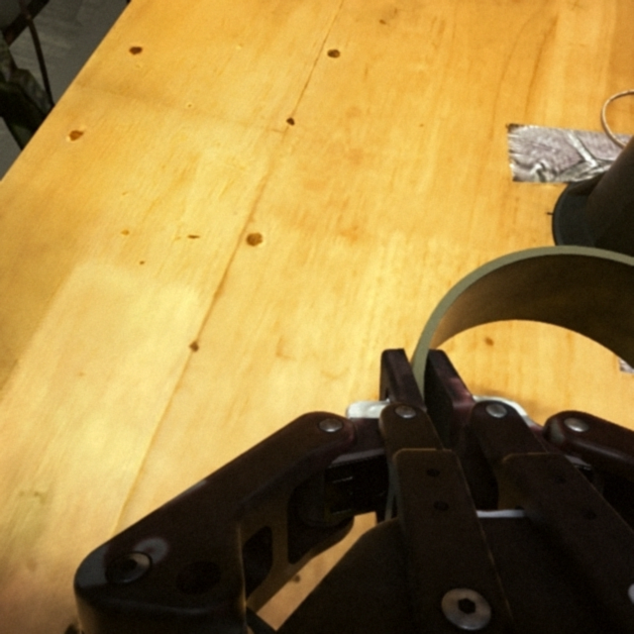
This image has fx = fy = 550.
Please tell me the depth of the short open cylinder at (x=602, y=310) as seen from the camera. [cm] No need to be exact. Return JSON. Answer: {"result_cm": 19}
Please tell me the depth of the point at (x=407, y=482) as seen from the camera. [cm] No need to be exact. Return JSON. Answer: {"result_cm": 9}
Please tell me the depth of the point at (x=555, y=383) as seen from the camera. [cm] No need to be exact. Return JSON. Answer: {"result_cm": 27}
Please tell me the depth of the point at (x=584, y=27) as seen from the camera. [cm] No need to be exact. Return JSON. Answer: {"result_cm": 39}
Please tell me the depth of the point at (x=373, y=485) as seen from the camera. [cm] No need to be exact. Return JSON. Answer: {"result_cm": 12}
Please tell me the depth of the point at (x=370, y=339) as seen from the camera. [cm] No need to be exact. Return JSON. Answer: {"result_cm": 28}
